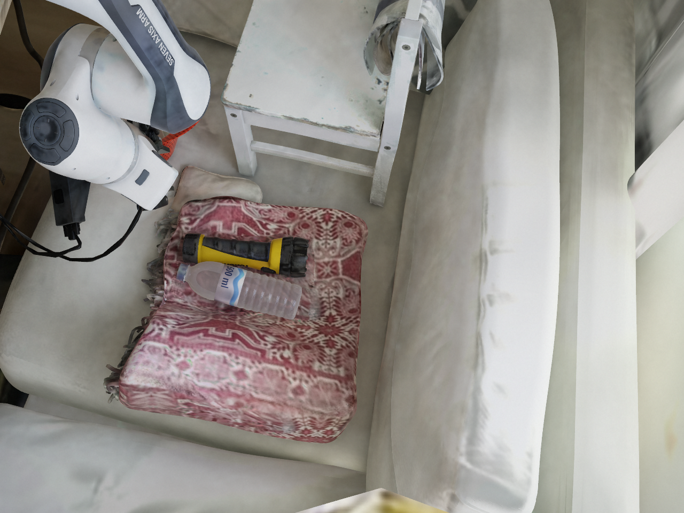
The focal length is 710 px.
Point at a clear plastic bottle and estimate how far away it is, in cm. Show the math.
Pixel: (214, 287)
Opposite edges: (186, 273), (298, 304)
Size in pixels = sqrt((298 - 186)^2 + (304 - 273)^2) = 116 px
Physical size ≈ 18.4 cm
Depth = focal length * physical size / size in pixels = 710 * 18.4 / 116 = 112.6 cm
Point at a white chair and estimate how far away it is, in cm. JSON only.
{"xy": [274, 77], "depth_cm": 114.2}
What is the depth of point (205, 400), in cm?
101.3
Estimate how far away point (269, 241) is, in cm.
119.2
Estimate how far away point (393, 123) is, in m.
1.07
